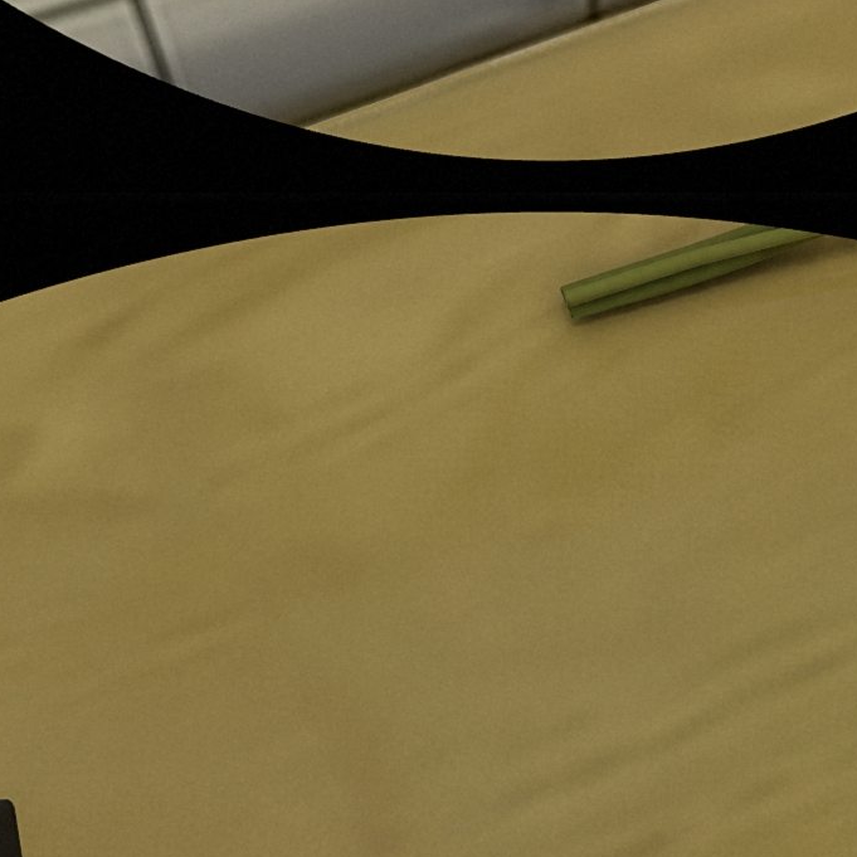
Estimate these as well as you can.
(1) How far are the tips of the gripper jaws from point (x=644, y=802)? In cm, please. Roughly is fine.
Solution: It's 10 centimeters.
(2) can u tell if point (x=20, y=376) is left or right of gripper
Solution: Left, no doubt.
(3) depth from camera for point (x=20, y=376)
In cm, please. Roughly is fine.
Solution: Roughly 27 centimeters from the viewpoint.
